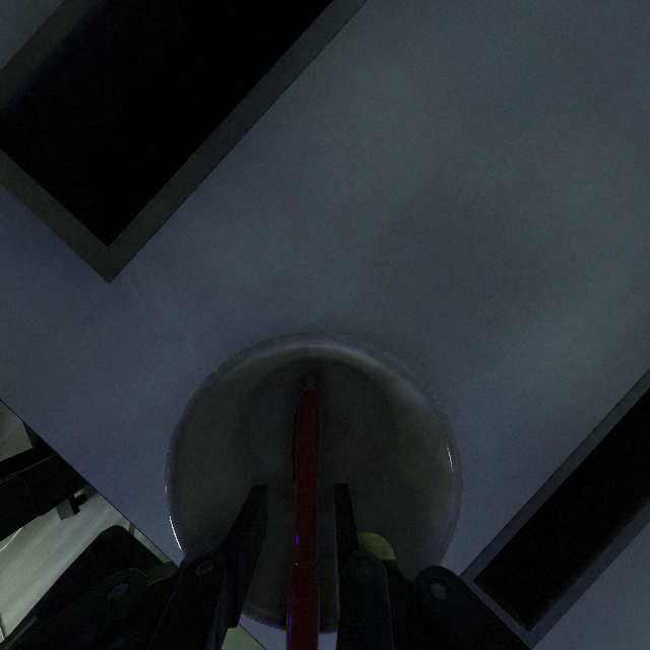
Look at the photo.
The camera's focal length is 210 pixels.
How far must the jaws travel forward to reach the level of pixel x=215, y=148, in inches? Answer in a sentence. In the pointing direction, the distance still to close between the jaws and pixel x=215, y=148 is 1.0 inches.
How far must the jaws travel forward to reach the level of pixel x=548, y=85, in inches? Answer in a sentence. In the pointing direction, the distance still to close between the jaws and pixel x=548, y=85 is 0.7 inches.
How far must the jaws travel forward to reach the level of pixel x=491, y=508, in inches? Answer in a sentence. In the pointing direction, the distance still to close between the jaws and pixel x=491, y=508 is 2.1 inches.
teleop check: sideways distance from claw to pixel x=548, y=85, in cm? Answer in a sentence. The side-to-side move that centers the gripper on pixel x=548, y=85 is 17.2 centimeters to the right.
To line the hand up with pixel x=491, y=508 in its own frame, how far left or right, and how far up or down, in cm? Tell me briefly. Shift 13.0 centimeters to the right and 3.6 centimeters down.
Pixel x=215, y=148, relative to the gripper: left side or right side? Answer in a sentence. Horizontally, pixel x=215, y=148 is offset from the gripper to the left.
